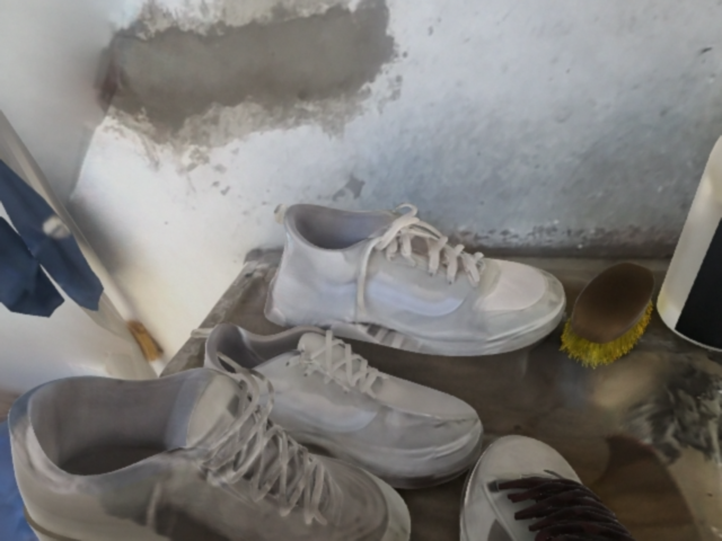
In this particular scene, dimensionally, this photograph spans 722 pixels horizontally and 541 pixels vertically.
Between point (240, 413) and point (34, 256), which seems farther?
point (34, 256)

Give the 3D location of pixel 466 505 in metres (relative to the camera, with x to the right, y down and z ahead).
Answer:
(0.081, 0.180, 0.306)

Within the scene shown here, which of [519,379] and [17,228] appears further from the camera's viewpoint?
[17,228]

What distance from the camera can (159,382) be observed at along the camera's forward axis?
1.038ft

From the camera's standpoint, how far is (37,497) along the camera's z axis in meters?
0.25

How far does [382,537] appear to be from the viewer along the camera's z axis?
28.3 centimetres

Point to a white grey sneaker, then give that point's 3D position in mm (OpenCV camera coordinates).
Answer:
(376, 258), at (14, -11, 379)

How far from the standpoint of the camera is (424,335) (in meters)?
0.39

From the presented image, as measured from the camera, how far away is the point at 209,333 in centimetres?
43.0

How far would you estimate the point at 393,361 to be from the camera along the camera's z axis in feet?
1.52

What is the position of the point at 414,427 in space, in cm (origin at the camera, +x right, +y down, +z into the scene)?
(4.8, 14.1, 35.9)

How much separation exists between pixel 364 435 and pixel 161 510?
0.17 metres

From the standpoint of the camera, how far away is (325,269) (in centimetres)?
38.4

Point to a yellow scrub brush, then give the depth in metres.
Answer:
(601, 310), 0.363 metres

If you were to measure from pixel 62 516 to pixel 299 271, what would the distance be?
0.25 m

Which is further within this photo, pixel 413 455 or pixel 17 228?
pixel 17 228

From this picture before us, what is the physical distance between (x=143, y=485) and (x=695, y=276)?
17.41 inches

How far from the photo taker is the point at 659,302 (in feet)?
1.29

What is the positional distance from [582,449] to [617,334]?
12.0 centimetres

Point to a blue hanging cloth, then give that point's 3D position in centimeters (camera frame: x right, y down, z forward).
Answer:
(61, 260), at (-45.4, -1.5, 60.8)
